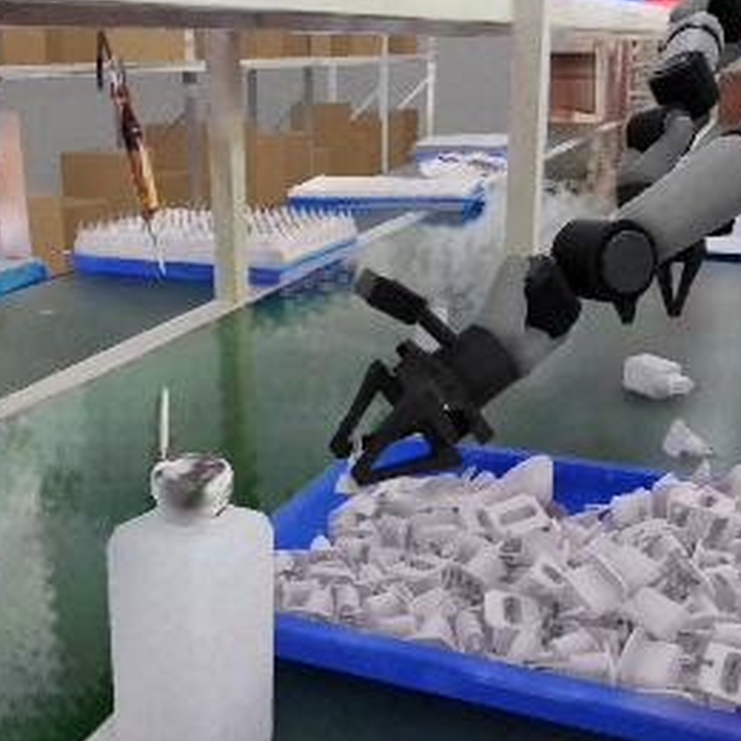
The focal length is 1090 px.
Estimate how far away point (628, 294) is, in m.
0.82
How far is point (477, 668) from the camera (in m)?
0.60
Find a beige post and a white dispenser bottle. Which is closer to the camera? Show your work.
Beige post: at (520, 200), depth ≈ 144.1 cm
White dispenser bottle: at (215, 668), depth ≈ 53.9 cm
Comparison: 53.9 < 144.1
Closer to the camera: white dispenser bottle
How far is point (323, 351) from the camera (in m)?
1.39
